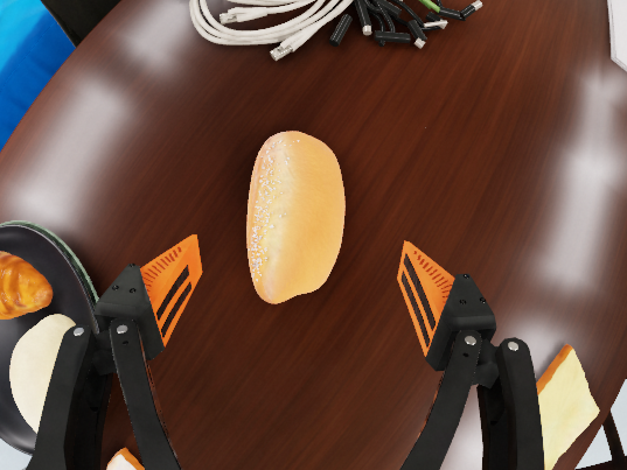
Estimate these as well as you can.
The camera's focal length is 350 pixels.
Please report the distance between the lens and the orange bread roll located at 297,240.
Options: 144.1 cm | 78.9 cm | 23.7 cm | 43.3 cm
23.7 cm
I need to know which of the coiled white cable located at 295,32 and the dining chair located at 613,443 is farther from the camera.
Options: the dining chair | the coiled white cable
the dining chair
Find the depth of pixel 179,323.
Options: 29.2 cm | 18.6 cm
29.2 cm
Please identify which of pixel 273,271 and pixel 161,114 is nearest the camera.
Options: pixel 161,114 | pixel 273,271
pixel 273,271
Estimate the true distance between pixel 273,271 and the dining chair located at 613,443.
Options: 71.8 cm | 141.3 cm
71.8 cm
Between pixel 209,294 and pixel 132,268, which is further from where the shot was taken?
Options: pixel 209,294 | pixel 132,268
pixel 209,294
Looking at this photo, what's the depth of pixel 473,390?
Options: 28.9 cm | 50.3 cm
28.9 cm
